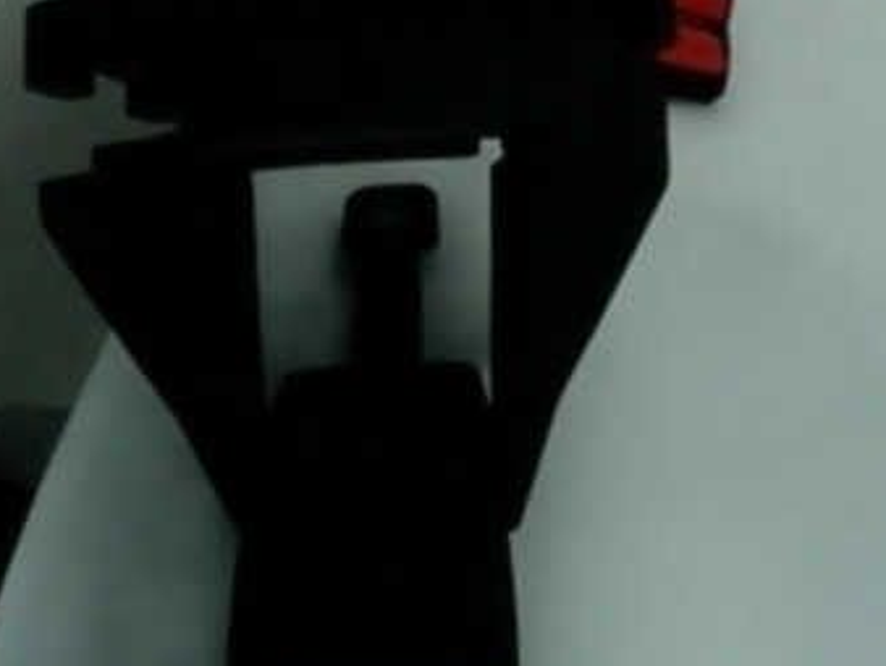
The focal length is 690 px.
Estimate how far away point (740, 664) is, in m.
0.138
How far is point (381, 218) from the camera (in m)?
0.215
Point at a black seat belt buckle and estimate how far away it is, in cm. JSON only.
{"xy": [355, 588], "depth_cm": 11.0}
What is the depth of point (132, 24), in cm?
8.7
